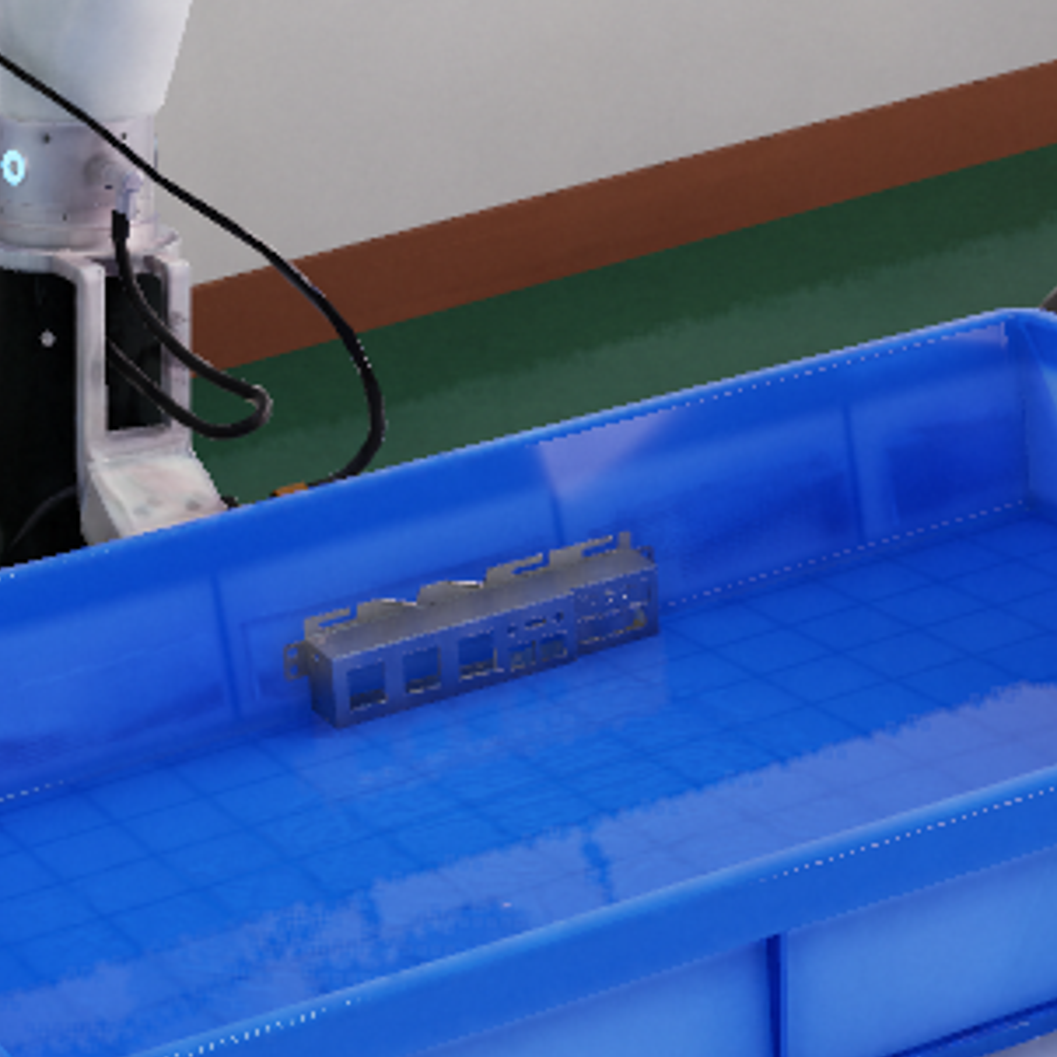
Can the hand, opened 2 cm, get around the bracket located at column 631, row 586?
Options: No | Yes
No
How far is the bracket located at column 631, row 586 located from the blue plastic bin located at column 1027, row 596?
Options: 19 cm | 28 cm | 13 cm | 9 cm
13 cm
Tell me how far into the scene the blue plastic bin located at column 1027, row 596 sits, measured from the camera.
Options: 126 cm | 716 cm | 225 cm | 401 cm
126 cm
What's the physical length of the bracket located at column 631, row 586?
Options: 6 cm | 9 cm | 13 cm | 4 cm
13 cm
